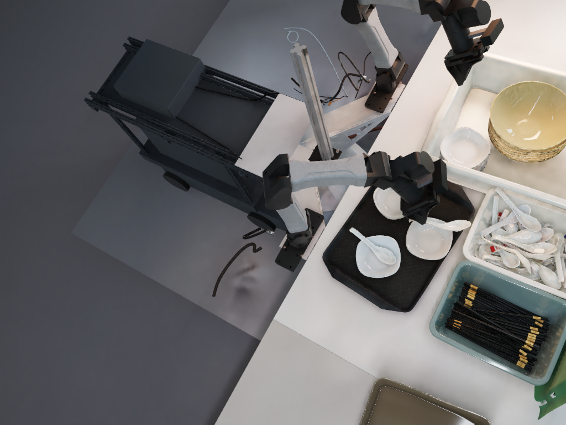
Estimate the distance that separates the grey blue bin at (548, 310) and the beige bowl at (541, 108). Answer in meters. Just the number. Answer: 0.57
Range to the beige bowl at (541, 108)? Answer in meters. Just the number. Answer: 1.62
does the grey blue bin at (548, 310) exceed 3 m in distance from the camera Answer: no
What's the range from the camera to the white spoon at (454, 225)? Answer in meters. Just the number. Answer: 1.53
